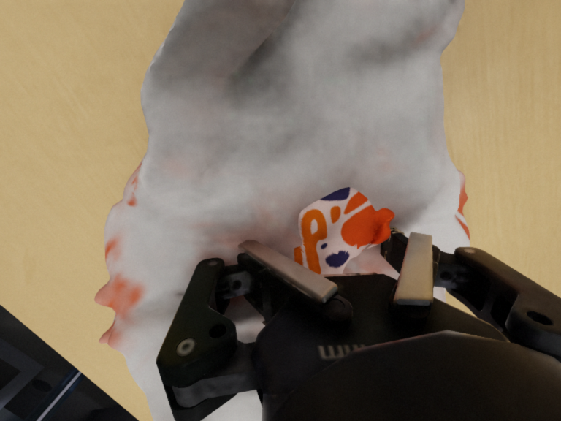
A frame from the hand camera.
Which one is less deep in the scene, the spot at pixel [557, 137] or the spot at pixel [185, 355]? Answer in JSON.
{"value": "spot at pixel [185, 355]"}
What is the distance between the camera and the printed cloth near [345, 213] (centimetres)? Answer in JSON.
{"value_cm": 12.8}
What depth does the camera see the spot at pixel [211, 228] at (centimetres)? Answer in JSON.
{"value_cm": 10.8}
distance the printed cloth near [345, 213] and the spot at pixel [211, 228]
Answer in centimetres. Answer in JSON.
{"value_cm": 8.1}
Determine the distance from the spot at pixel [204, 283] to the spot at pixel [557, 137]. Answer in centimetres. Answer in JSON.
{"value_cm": 31.8}
